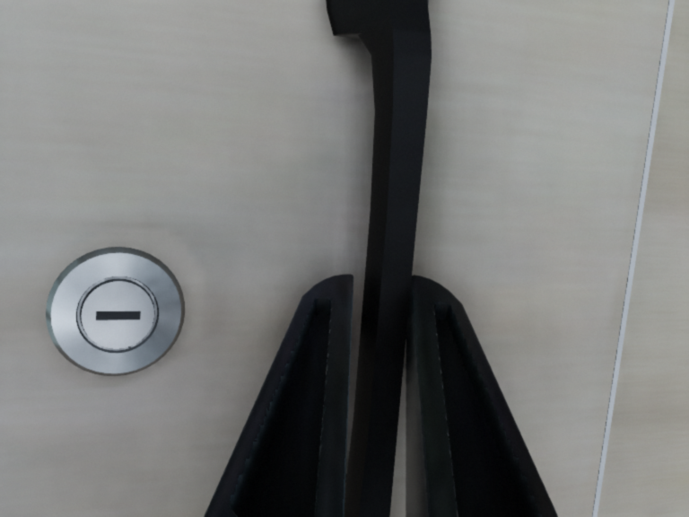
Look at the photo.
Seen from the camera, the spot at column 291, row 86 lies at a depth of 4.8in.
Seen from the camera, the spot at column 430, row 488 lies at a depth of 3.1in.
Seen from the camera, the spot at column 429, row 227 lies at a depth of 5.4in.
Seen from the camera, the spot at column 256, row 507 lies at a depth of 3.1in.
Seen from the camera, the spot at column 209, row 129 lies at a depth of 4.7in.
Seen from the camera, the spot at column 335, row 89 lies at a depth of 5.0in.
